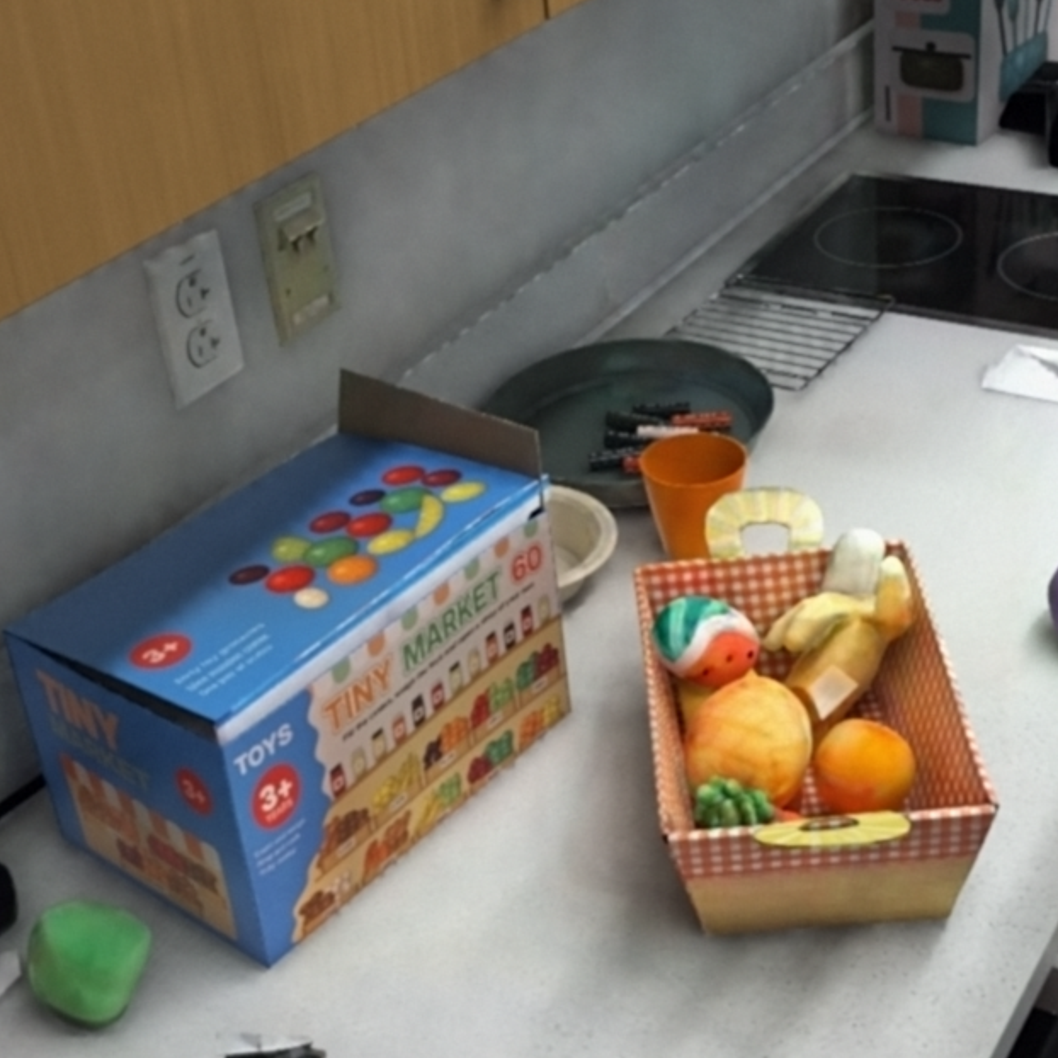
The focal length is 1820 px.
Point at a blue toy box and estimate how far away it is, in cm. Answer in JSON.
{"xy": [230, 667], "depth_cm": 100.5}
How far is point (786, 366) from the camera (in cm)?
163.6
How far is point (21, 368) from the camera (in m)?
1.151
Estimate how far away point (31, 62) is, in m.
0.650
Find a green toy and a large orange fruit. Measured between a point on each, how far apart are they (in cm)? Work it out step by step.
Green toy: pixel (72, 956), depth ≈ 100.2 cm
Large orange fruit: pixel (733, 732), depth ≈ 105.5 cm
Offset in the image plane ≈ 38.6 cm
Depth offset = 105.5 - 100.2 = 5.3 cm
Total distance = sqrt(offset in the image plane^2 + depth offset^2) = sqrt(38.6^2 + 5.3^2) = 39.0 cm
